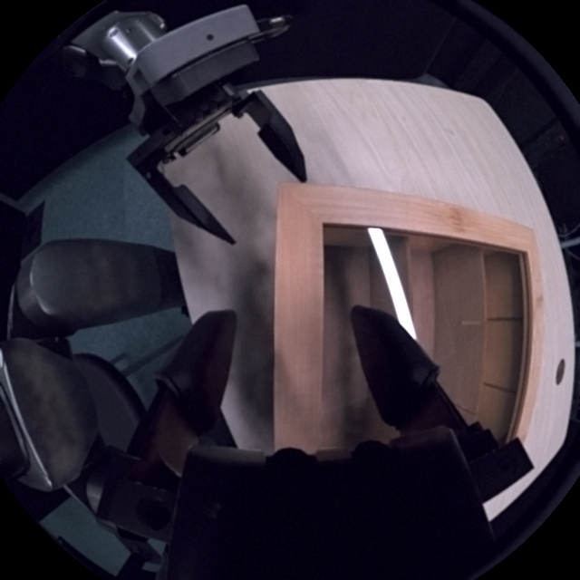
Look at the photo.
1. How far ahead of your fingertips is point (167, 101), counting only the way the gripper faces (centimetres)?
1.7 cm
2. Determine the lateral and vertical displacement of the end effector required to align it with point (167, 101) in the end effector's frame. In centimetres, please.
Left 5.5 cm, then up 9.6 cm
3. Measure the sideways offset of point (240, 200) from the jaws. In centimetres, please.
Left 4.4 cm
4. Horizontal and vertical move so the jaws point at point (462, 197) (centimetres)?
Right 21.4 cm, then up 5.1 cm
5. Along the line the hand is pointing, how far ahead of the fingertips does point (462, 197) lie (centimetres)?
15.4 cm
